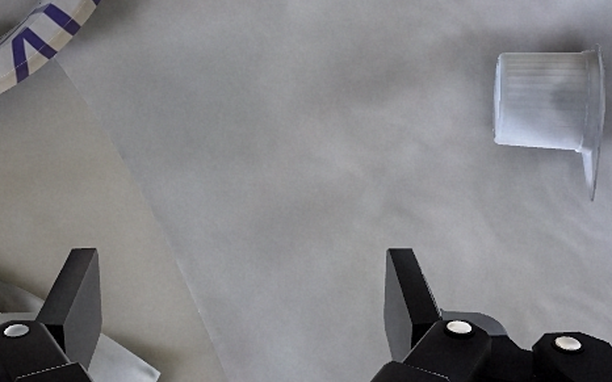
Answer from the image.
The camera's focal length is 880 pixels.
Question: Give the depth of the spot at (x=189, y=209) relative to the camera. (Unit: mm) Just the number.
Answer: 291

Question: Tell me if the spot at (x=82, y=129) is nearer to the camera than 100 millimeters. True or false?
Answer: False.

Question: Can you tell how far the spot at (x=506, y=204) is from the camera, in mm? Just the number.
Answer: 295

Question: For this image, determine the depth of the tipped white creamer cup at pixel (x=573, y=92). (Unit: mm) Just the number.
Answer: 263

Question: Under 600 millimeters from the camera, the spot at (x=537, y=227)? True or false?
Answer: True.

